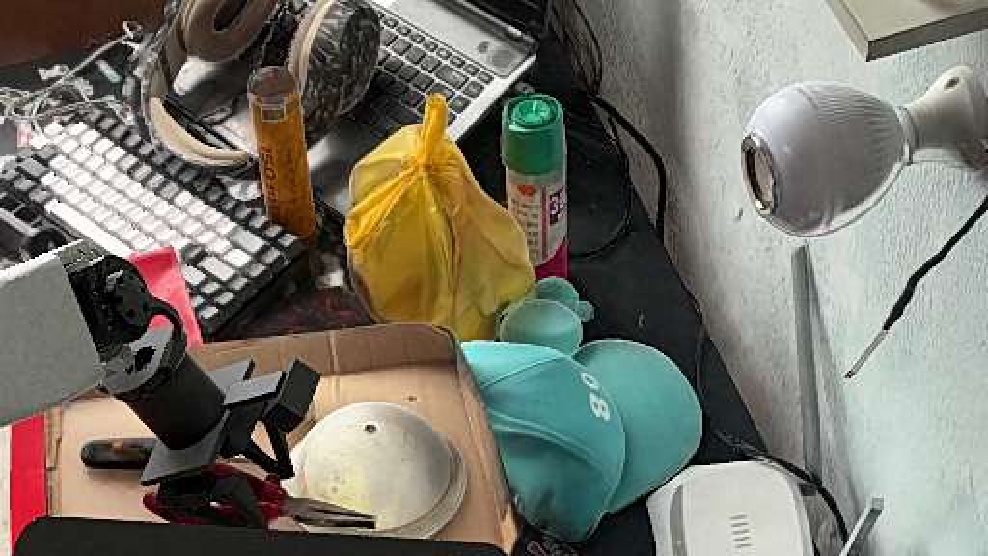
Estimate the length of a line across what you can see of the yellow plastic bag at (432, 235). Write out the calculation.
Real size: about 14.5 cm
Endpoints: (352, 283), (493, 199)
Apparent size = sqrt((493 - 352)^2 + (283 - 199)^2) = 164 px
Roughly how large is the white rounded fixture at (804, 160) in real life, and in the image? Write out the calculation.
Real size: about 10.4 cm
Endpoints: (744, 181), (902, 129)
Apparent size = sqrt((902 - 744)^2 + (181 - 129)^2) = 166 px
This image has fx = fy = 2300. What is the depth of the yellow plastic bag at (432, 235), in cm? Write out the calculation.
Distance from the camera = focal length * real size / apparent size = 2300 * 14.5 / 164 = 203.4 cm
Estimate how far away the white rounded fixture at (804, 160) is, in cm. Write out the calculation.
Distance from the camera = focal length * real size / apparent size = 2300 * 10.4 / 166 = 144.1 cm
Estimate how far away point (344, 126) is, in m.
2.165
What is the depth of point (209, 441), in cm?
161.8
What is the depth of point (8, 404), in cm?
146.4
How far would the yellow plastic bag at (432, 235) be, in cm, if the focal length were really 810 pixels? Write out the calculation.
Distance from the camera = focal length * real size / apparent size = 810 * 14.5 / 164 = 71.6 cm
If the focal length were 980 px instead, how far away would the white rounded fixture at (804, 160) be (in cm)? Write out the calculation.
Distance from the camera = focal length * real size / apparent size = 980 * 10.4 / 166 = 61.4 cm
